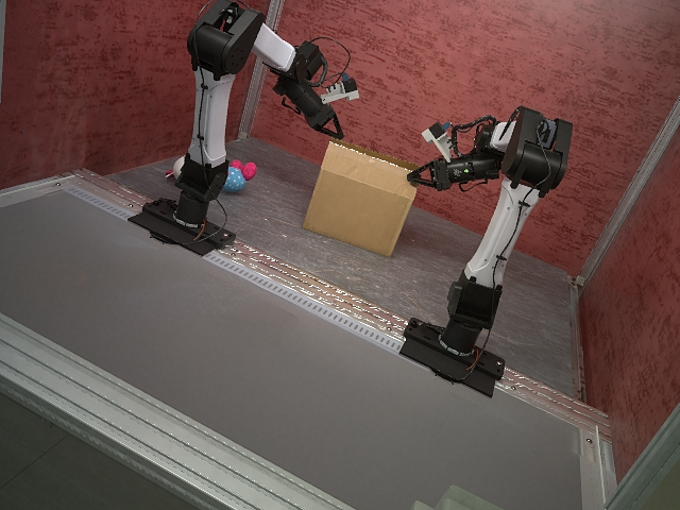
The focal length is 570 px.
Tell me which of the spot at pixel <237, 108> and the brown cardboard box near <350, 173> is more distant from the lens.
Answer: the spot at pixel <237, 108>
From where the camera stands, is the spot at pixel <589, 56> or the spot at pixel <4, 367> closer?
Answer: the spot at pixel <4, 367>
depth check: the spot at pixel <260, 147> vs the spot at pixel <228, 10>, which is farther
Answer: the spot at pixel <260, 147>
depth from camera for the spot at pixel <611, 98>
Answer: 1.57 m
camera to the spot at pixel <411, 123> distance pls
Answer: 1.78 m
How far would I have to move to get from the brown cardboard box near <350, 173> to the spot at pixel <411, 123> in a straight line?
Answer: 0.52 m
